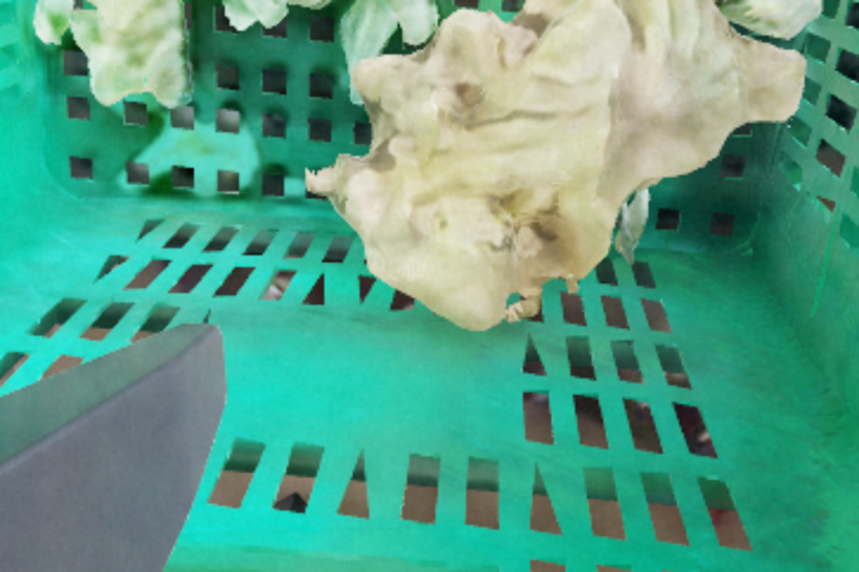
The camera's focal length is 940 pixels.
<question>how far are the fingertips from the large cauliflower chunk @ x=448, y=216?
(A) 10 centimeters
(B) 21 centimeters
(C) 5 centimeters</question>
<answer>B</answer>
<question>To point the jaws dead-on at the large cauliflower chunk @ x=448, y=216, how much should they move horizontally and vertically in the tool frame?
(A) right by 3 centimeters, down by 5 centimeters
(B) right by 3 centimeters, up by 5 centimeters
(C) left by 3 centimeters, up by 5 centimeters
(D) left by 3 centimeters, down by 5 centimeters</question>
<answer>D</answer>
